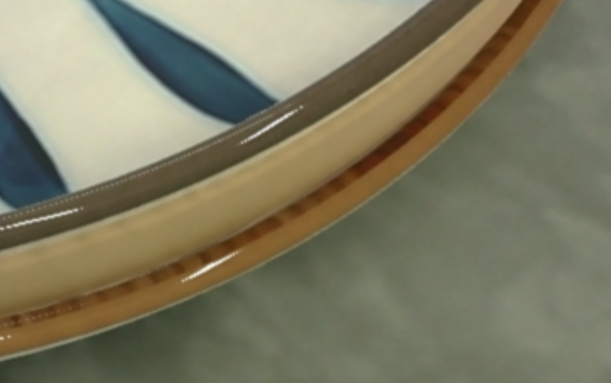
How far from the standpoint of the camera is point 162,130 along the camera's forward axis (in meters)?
0.57

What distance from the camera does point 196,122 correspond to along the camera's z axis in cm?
57.4

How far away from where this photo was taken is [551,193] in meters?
0.63

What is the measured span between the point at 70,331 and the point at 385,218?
0.07 meters

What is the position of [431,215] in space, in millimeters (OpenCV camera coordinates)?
(15, 3, 628)

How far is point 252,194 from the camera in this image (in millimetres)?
564

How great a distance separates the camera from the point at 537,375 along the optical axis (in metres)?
0.61

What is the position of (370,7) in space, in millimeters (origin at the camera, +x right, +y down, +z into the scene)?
(7, -21, 584)

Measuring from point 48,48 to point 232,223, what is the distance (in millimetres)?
34

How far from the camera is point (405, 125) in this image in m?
0.58

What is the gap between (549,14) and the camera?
597 millimetres

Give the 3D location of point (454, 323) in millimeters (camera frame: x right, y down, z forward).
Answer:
(18, 16, 617)

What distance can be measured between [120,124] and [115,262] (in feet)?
0.07

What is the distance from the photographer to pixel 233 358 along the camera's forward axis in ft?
2.01

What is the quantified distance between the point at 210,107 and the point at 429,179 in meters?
0.06

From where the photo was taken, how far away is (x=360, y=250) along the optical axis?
624 mm
